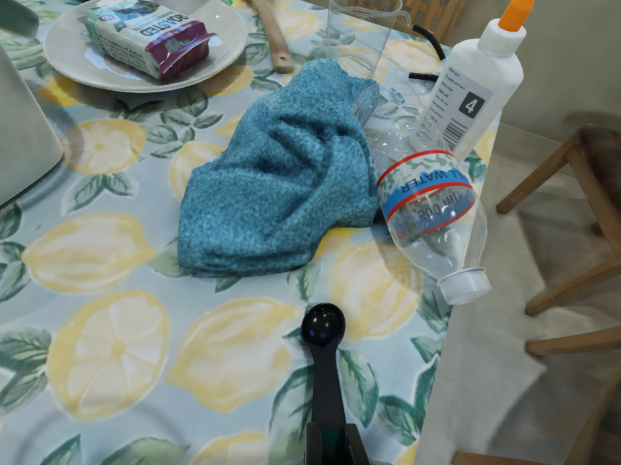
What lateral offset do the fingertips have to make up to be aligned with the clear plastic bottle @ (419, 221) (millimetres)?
right 65 millimetres
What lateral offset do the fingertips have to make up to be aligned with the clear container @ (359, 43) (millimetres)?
right 47 millimetres
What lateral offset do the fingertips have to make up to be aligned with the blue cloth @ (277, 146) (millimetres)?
left 34 millimetres
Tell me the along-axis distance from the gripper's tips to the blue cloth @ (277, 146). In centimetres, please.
~6.5 centimetres
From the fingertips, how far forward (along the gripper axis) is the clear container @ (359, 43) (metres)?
~0.138 metres
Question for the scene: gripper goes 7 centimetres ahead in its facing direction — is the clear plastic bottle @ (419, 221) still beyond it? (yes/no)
no
